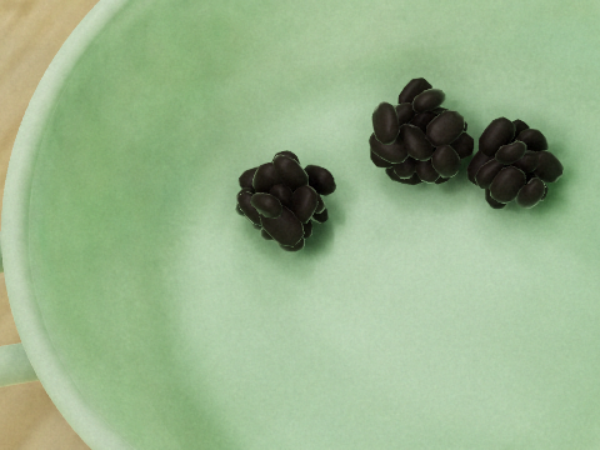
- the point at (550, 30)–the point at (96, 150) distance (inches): 4
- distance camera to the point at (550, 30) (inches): 16
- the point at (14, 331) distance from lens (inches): 16
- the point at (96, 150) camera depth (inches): 16
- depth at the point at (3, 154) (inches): 17
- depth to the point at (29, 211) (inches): 14
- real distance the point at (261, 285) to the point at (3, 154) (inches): 3
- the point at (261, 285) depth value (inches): 16
